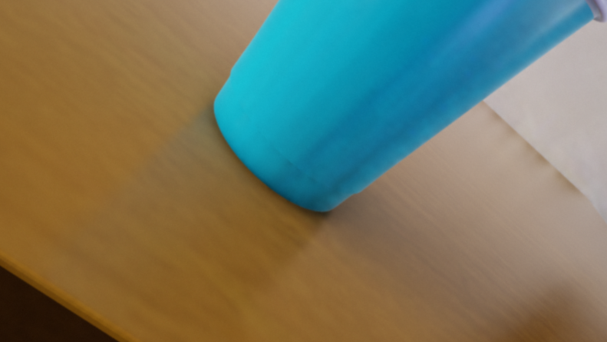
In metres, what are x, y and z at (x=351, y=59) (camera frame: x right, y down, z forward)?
(0.015, -0.034, 0.177)

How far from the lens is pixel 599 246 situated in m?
0.66

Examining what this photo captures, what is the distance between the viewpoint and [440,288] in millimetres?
251

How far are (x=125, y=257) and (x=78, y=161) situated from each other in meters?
0.03

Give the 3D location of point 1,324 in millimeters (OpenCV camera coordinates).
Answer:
(-62, 32, 119)

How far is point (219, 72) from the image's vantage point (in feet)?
0.81

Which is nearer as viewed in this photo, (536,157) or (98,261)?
(98,261)

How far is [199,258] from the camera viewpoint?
0.15 m

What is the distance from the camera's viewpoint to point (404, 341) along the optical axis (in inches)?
7.76

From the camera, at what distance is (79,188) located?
13.9cm

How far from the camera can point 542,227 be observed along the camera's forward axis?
506 mm

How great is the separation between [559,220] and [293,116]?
487mm

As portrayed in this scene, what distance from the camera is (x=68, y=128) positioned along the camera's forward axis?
0.15 m

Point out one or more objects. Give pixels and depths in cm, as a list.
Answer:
- blue cup [404, 21]: 16.8 cm

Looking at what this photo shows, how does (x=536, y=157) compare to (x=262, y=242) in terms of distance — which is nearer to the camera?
(x=262, y=242)

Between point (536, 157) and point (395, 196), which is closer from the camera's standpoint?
point (395, 196)

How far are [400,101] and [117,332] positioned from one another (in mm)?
108

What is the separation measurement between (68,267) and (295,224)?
0.09 meters
